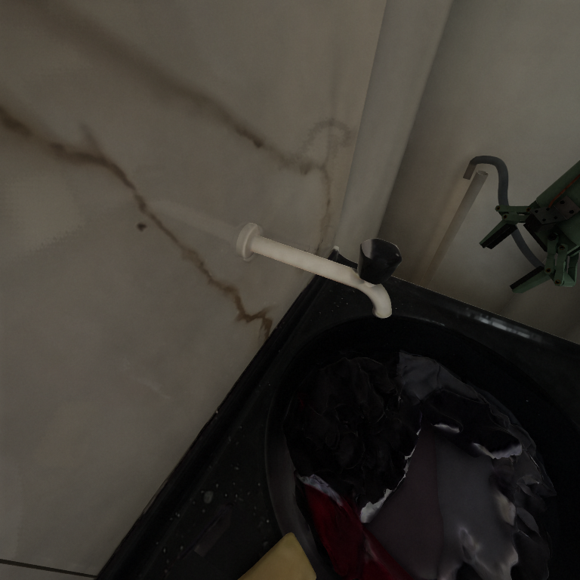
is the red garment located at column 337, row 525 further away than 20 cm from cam yes
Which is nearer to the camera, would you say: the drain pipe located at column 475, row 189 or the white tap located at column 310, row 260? the white tap
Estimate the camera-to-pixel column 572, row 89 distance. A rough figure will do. around 94 cm
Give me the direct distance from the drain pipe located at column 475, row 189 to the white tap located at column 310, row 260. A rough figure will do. around 113 cm
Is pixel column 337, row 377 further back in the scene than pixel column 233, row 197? yes
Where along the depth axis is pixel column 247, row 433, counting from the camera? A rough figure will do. around 43 cm
